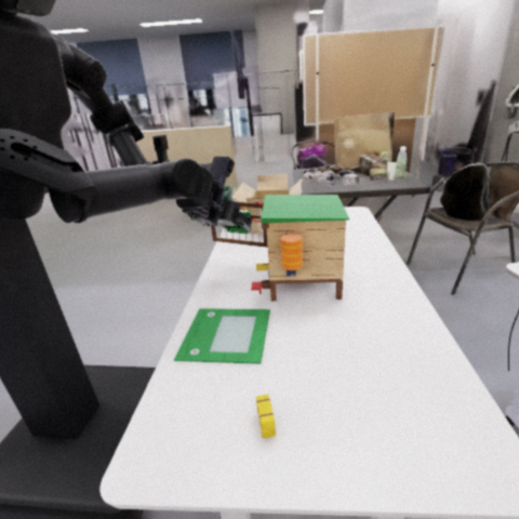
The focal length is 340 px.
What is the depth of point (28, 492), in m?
1.01
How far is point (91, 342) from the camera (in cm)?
201.1
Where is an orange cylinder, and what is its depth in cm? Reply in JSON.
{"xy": [293, 256], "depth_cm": 72.8}
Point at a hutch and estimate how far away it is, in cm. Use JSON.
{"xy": [323, 229], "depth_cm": 75.1}
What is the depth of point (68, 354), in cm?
112.1
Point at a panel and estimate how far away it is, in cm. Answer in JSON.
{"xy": [244, 343], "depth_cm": 70.0}
